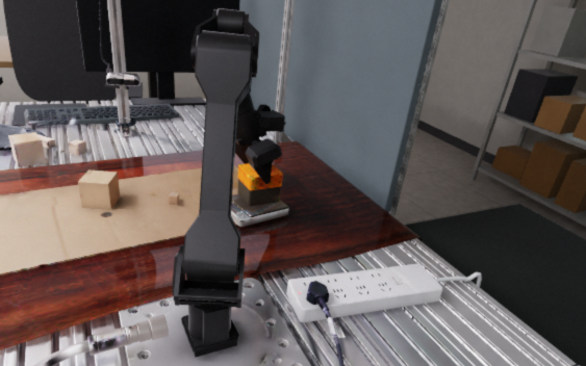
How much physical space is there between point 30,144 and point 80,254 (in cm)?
43.8

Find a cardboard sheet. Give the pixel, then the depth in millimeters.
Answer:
[25,230], 795 millimeters

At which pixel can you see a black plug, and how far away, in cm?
(321, 290), 65.8 cm

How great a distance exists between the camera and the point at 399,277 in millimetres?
741

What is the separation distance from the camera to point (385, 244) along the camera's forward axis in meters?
0.887

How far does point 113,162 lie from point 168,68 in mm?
603

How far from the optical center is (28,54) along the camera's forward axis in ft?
6.584

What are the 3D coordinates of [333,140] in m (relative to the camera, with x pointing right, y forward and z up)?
(0.119, 1.238, 0.117)

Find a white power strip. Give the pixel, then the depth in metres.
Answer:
(382,296), 0.687 metres

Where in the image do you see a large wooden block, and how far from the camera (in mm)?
(96,192), 875 mm

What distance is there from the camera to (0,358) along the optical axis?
1.775ft

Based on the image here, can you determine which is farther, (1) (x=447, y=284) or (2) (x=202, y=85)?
(1) (x=447, y=284)

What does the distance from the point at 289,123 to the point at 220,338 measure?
3.296 feet

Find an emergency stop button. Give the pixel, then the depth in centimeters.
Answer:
(261,191), 92.2 centimeters

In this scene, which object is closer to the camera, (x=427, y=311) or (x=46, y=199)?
(x=427, y=311)

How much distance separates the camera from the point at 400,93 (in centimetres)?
97.4

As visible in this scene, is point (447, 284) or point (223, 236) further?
point (447, 284)

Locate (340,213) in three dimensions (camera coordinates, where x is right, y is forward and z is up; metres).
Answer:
(0.113, 0.992, -0.074)

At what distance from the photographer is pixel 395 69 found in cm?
98.2

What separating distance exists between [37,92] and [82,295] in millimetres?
1761

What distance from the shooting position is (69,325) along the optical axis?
586 mm

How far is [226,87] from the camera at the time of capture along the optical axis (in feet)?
1.789

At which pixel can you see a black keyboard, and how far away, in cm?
(66,118), 132.1 cm
